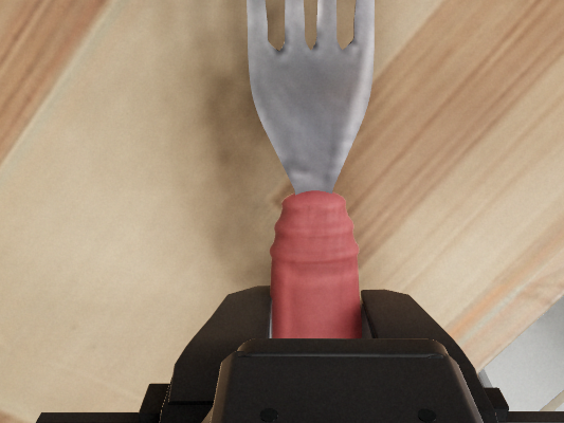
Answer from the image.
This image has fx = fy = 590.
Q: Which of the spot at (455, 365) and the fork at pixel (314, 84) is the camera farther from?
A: The fork at pixel (314, 84) is more distant.
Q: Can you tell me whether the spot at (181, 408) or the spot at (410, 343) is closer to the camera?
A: It looks like the spot at (410, 343) is nearer.
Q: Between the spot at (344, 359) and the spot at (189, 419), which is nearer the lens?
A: It looks like the spot at (344, 359) is nearer.
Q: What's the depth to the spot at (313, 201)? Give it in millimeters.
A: 123 millimeters from the camera.
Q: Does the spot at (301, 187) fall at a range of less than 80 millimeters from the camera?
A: no
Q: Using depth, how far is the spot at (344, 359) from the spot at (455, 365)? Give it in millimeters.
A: About 13 millimeters.
